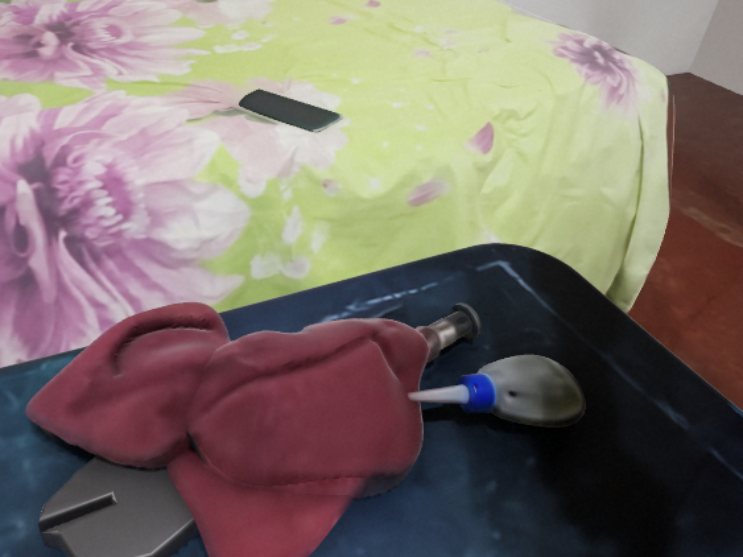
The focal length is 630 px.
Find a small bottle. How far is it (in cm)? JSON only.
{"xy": [554, 390], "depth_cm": 27.2}
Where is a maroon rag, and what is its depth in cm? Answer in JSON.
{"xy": [252, 412], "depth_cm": 22.6}
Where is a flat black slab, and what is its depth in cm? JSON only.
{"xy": [271, 104], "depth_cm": 91.0}
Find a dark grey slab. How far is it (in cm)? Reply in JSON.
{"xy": [110, 525], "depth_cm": 22.8}
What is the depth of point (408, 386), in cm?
26.5
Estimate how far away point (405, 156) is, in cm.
85.6
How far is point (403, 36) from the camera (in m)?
1.155
